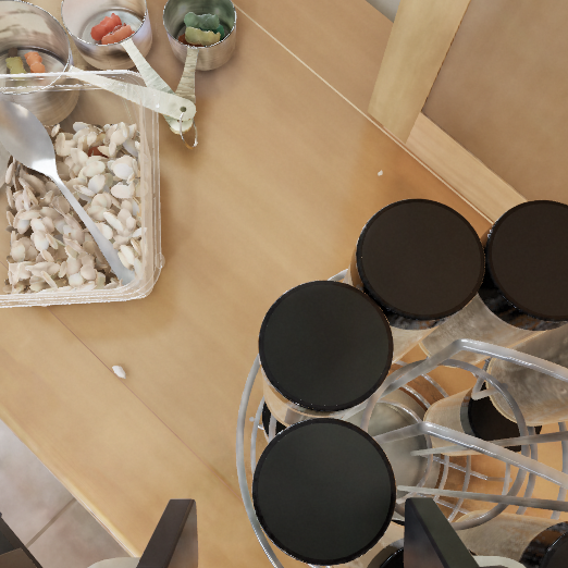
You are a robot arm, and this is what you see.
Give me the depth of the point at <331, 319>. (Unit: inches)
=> 6.5
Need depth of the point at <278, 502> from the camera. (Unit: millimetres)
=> 144
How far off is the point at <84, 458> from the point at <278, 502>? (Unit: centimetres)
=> 27.7
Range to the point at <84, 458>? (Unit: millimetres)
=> 367
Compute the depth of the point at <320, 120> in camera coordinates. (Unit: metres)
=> 0.475
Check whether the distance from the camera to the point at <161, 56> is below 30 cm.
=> no
